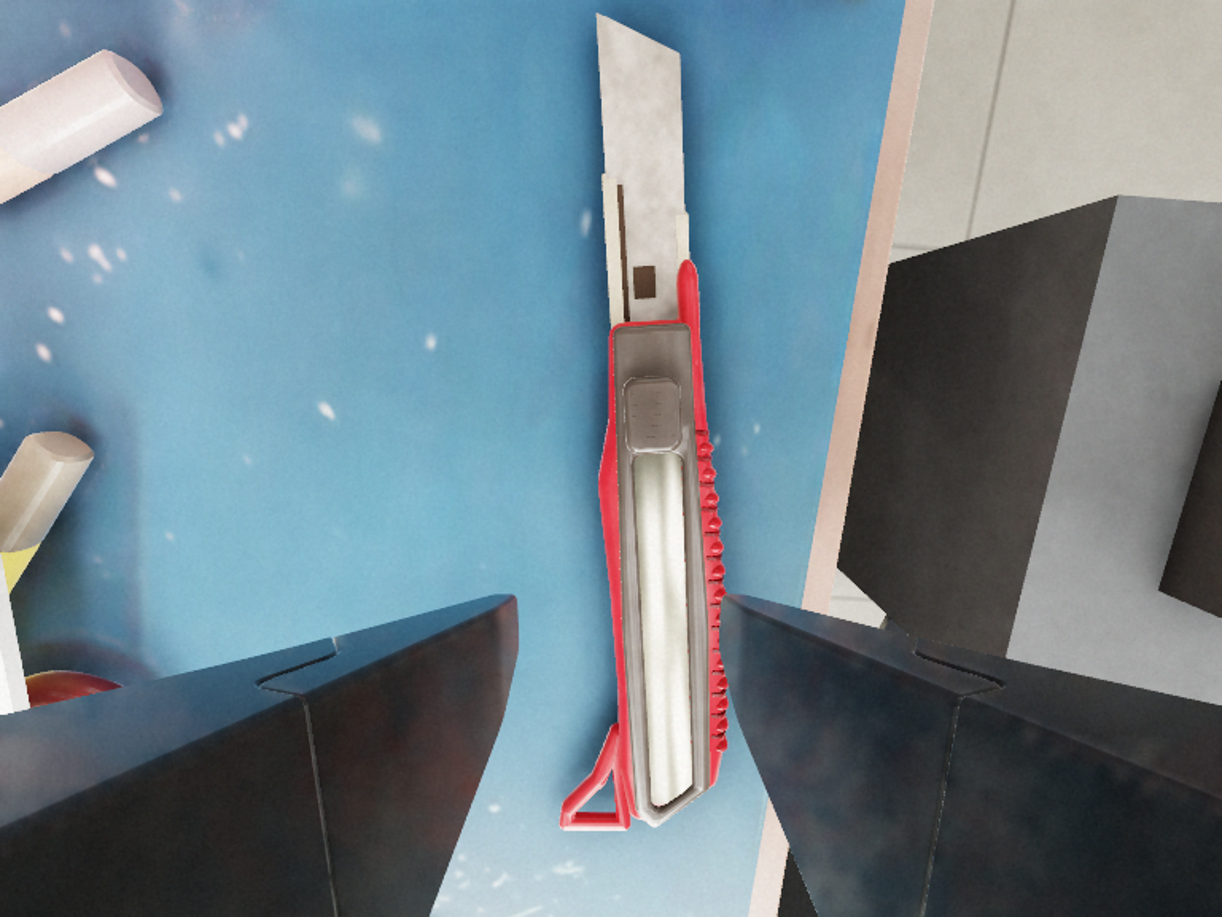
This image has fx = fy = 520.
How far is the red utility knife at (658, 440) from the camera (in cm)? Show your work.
Actual span ≈ 18.2 cm
Edge pixels: (641, 819), (677, 52)
Apparent span = √((677 - 641)² + (819 - 52)²) = 768 px
Depth = focal length · actual span / apparent span = 520 · 18.2 / 768 = 12.3 cm
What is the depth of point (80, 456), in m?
0.124
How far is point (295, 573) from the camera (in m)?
0.138
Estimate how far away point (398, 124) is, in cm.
11.7
